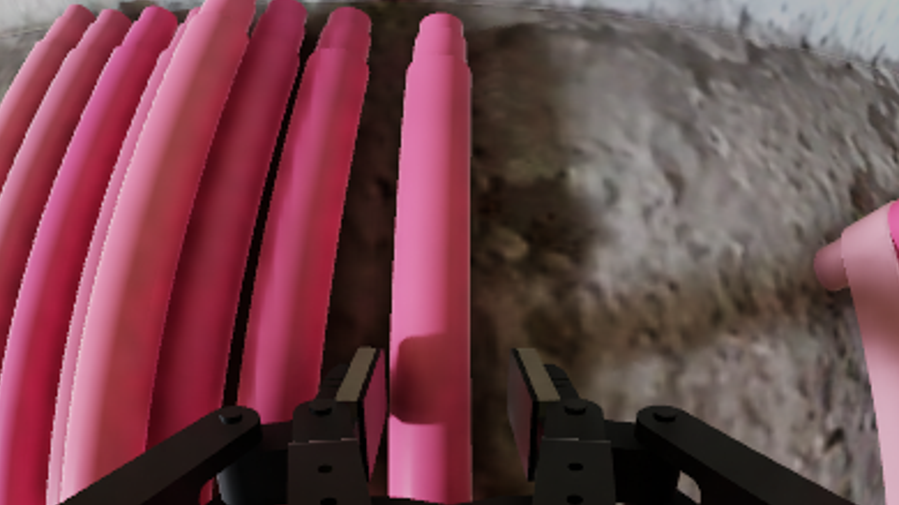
**Question:** In this camera frame, is the pink tube at (422,206) above or below where the gripper is pointing, i.e. should it move up or down? Reply in plain English.
**Answer:** That's a move up.

**Question:** Are the jaws nearer the spot at pixel (31,153) or the spot at pixel (429,326)? Reply in plain English.
**Answer:** Should be the spot at pixel (429,326).

**Question:** You're looking through the wrist camera. How would you move to aim straight at the spot at pixel (74,162)? Reply in plain English.
**Answer:** That's 5 inches to the left and 3 inches up.

**Question:** Distance the end effector must still advance to draw even with the spot at pixel (74,162)? Reply in plain English.
**Answer:** 1 inch in the pointing direction.

